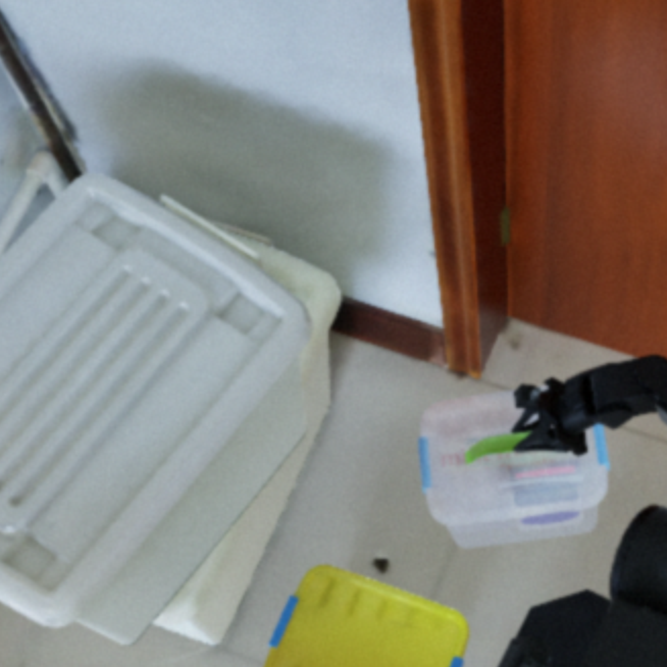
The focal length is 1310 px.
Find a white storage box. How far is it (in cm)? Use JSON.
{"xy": [143, 582], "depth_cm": 166.4}
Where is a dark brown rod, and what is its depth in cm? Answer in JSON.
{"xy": [43, 117], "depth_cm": 199.2}
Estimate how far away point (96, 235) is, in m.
1.660
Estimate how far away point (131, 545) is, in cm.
150.3
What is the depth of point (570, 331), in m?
2.299
